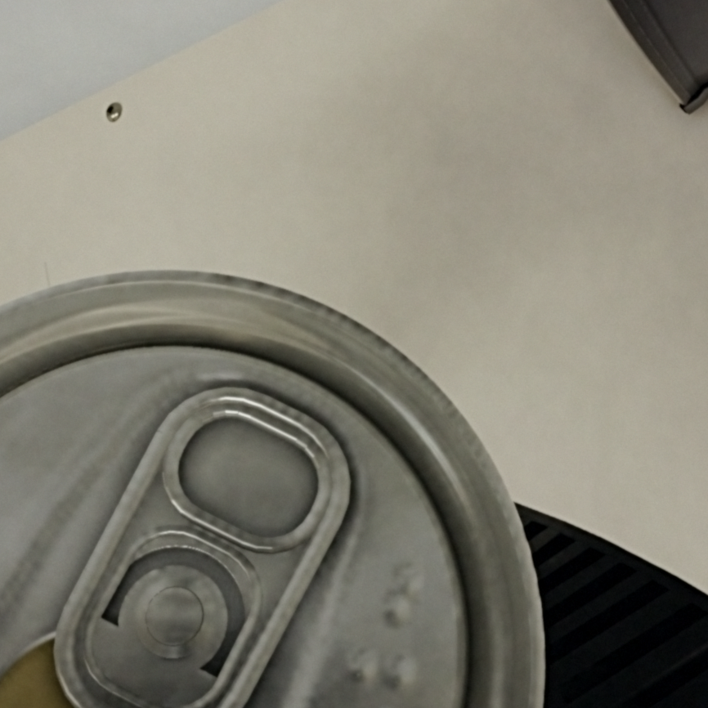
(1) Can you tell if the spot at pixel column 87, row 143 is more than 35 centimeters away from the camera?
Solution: Yes
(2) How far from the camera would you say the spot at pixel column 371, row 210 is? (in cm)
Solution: It's 42.6 centimeters away.
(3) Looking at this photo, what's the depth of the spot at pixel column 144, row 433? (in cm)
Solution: Somewhere near 7.1 centimeters.
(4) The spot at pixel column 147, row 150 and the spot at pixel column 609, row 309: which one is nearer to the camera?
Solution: The spot at pixel column 609, row 309 is closest.
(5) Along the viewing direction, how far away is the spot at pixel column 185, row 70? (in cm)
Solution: 51.6 centimeters, roughly.
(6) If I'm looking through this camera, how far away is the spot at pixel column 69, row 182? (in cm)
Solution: Maybe 55.5 centimeters.
